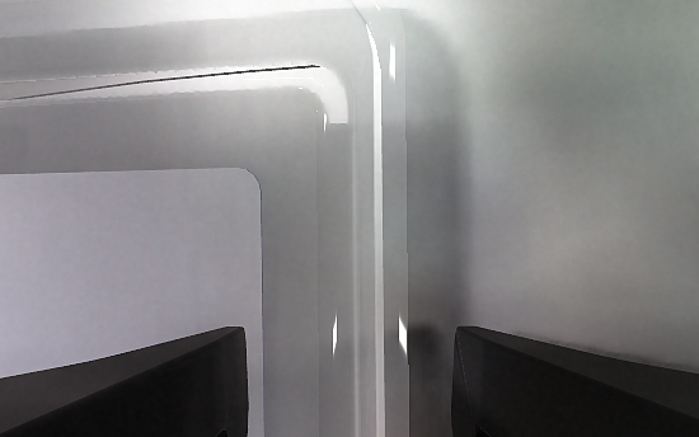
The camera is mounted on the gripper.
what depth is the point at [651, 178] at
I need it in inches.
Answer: Depth: 3.6 inches.
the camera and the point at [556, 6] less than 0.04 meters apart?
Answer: no
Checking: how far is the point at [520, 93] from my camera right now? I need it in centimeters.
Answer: Looks like 9.4 centimeters.
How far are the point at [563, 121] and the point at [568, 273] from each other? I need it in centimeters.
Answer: Approximately 2.2 centimeters.
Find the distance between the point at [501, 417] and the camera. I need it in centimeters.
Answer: 6.2 centimeters or so.
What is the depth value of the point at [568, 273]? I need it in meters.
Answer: That's 0.094 meters.
